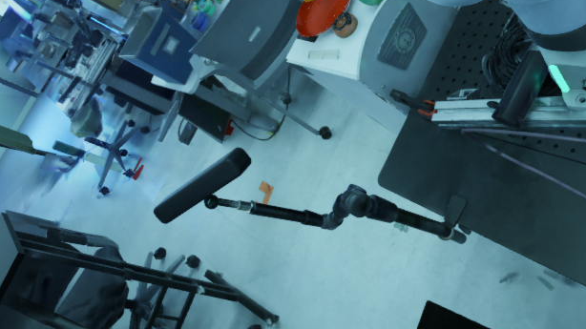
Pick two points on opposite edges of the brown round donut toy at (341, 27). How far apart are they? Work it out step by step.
Actual span ≈ 6.2 cm
Edges: (335, 35), (354, 15)
Span in pixels = √((354 - 335)² + (35 - 15)²) = 28 px
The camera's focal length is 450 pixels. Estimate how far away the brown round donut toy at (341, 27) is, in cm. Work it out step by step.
Distance from the camera = focal length · actual span / span in pixels = 450 · 6.2 / 28 = 99.6 cm
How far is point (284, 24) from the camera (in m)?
1.986
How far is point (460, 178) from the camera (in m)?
0.787
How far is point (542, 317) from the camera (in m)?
1.238
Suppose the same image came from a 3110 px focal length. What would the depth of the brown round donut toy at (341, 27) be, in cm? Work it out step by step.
Distance from the camera = focal length · actual span / span in pixels = 3110 · 6.2 / 28 = 688.6 cm
